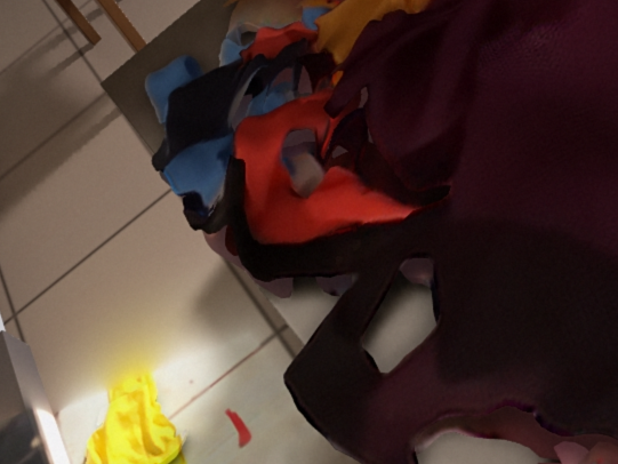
Q1. i need the depth for the black fabric scrap at 203,108
Answer in cm. No need to be exact.
A1. roughly 37 centimeters

Q2. How far is the spot at pixel 467,344 from where the picture was taken in cm? No need to be exact.
A2. roughly 25 centimeters

Q3. Which has the lower depth value, the spot at pixel 245,362 or the blue fabric scrap at 155,90?
A3. the blue fabric scrap at 155,90

Q4. what depth is the spot at pixel 498,312 at
Answer in cm. No need to be exact.
A4. roughly 25 centimeters

Q5. How far back from the lens is the spot at pixel 66,170 in cm? No need to be exact.
A5. roughly 173 centimeters

